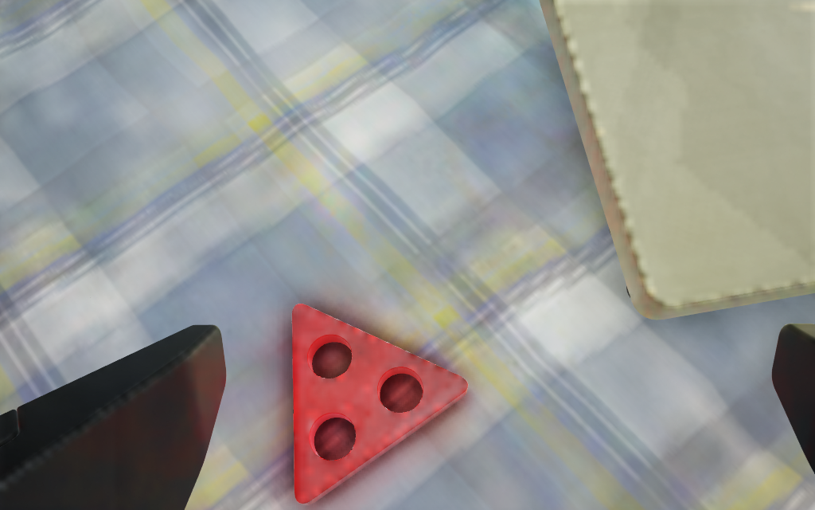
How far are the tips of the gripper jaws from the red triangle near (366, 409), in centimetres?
8
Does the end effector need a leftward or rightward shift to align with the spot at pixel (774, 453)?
right
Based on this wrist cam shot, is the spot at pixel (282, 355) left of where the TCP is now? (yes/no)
Yes
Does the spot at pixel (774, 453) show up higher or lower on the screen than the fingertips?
Lower
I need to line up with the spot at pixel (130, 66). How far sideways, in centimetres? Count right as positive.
-11
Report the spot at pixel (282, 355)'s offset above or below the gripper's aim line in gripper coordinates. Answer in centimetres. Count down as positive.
4
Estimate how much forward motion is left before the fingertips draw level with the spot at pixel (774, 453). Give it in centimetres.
6
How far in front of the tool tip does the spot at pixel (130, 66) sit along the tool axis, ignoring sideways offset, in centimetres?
15
